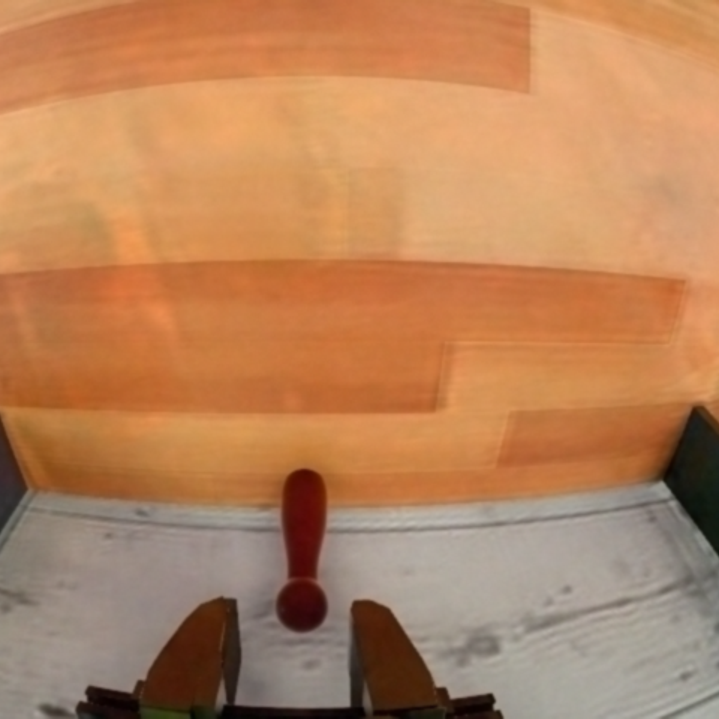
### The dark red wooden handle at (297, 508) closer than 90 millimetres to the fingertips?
Yes

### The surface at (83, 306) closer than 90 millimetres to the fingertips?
No

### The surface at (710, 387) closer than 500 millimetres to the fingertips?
Yes

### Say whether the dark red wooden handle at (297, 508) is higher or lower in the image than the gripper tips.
Higher

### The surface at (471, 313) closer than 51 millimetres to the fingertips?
No

